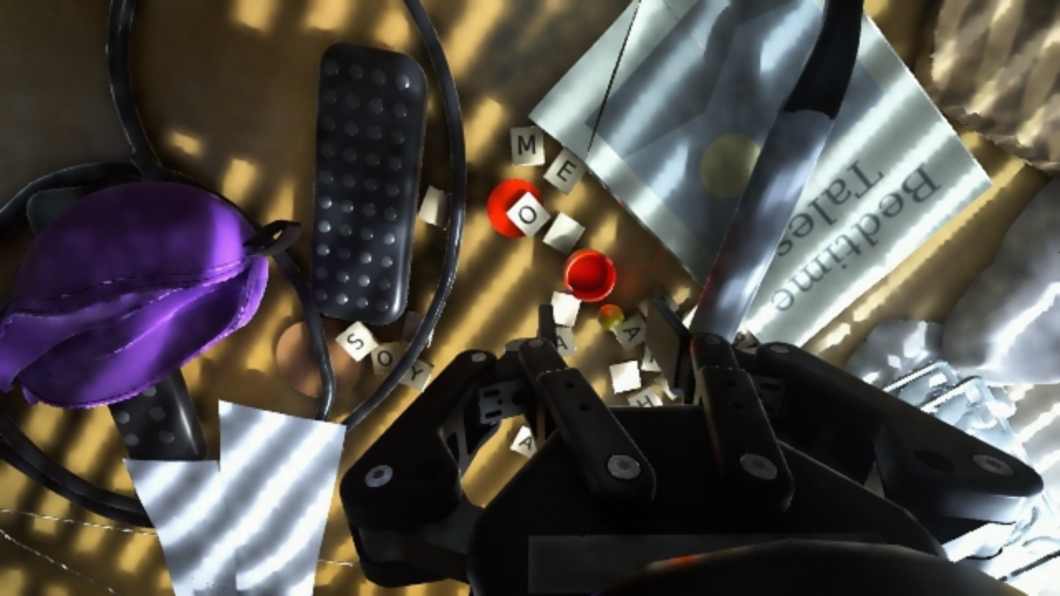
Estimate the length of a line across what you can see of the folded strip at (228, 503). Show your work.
Actual size ≈ 13.3 cm
Endpoints: (134, 485), (326, 523)
Size in the image = √((326 − 134)² + (523 − 485)²) = 196 px
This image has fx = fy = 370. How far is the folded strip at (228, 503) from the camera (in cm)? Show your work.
Distance from the camera = focal length × actual size / size in the image = 370 × 13.3 / 196 = 25.1 cm
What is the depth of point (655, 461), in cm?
8.0
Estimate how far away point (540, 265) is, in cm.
23.3
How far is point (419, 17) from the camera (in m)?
0.19
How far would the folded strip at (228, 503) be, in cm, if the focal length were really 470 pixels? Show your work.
Distance from the camera = focal length × actual size / size in the image = 470 × 13.3 / 196 = 31.9 cm
